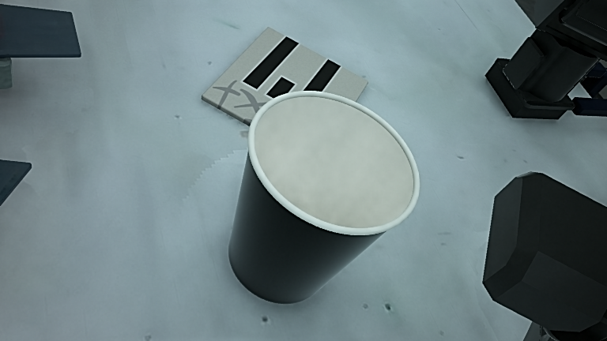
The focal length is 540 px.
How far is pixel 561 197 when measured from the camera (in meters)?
0.222

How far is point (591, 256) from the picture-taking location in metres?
0.207

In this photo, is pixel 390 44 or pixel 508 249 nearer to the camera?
pixel 508 249

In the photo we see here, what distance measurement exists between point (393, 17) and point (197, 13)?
21.3 cm

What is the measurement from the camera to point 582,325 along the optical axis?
205 millimetres

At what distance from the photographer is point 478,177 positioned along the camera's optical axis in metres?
0.439

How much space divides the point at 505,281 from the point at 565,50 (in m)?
0.333

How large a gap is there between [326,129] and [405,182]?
55mm

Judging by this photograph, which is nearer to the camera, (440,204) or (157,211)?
(157,211)

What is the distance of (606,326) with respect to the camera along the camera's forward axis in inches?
8.48

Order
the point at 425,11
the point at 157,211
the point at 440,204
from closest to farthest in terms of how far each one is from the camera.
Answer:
the point at 157,211, the point at 440,204, the point at 425,11

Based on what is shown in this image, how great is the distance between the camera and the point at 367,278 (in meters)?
0.340

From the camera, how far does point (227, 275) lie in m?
0.309

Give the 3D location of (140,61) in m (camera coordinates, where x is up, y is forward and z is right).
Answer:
(0.080, 0.394, -0.120)

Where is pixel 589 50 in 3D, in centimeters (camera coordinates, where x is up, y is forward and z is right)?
(10.4, 46.4, 24.7)

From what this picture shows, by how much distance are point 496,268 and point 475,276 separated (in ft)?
0.554

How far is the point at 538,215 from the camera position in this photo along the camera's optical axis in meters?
0.212

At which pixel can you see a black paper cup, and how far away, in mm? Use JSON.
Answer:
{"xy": [292, 237], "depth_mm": 245}
